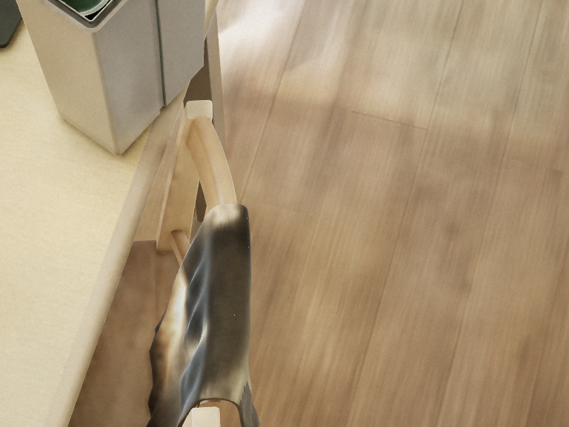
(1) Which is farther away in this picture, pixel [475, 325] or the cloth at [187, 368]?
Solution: Pixel [475, 325]
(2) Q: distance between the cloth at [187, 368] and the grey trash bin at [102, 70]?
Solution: 1.3 feet
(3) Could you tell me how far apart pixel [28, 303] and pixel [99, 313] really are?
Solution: 0.3 feet
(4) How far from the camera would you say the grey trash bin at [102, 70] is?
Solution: 6.3 feet
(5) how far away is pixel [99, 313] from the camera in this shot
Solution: 6.8 feet
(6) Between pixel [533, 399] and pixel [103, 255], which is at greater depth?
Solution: Pixel [533, 399]
